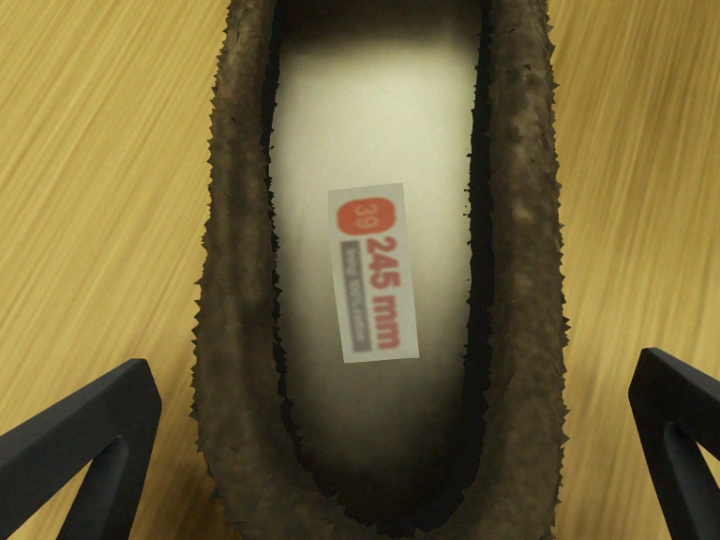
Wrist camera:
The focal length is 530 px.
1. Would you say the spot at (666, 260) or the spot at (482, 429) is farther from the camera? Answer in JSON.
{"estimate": "spot at (666, 260)"}
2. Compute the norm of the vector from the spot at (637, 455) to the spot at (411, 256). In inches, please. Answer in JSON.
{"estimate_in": 3.5}
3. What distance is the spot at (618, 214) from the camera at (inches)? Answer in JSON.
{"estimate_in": 6.6}
